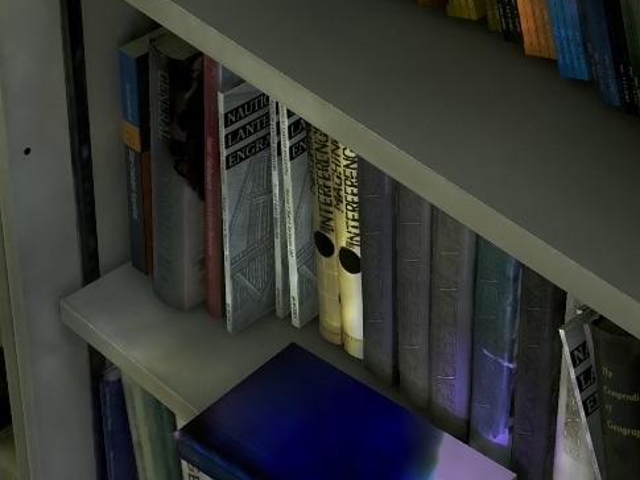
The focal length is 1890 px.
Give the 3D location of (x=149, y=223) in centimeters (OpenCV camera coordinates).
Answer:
(-14.5, -1.4, 161.9)

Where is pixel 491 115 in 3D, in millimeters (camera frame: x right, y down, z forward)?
(110, -80, 1210)

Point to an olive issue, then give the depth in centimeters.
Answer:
[492,21], 127.2 centimeters

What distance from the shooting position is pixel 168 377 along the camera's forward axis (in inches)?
61.46

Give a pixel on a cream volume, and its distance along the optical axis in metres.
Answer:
(342, 165), 1.471 metres

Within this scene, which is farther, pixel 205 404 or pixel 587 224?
pixel 205 404

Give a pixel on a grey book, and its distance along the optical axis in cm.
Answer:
[453,344], 146.0 cm

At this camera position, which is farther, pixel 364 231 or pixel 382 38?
pixel 364 231

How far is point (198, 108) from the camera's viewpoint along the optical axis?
4.870ft

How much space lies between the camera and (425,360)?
1504 mm

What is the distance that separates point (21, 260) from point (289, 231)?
0.226 meters

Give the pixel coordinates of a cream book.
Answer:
(322, 247)

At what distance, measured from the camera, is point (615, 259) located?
1106mm

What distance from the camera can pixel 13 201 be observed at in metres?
1.534

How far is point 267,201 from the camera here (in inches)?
60.99

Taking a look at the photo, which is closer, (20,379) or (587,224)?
(587,224)

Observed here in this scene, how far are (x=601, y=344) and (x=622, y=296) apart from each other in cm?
14.2

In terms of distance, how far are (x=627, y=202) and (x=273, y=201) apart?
1.493 feet

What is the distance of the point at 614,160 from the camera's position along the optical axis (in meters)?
1.178

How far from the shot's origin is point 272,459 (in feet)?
4.761

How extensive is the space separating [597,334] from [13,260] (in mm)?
565
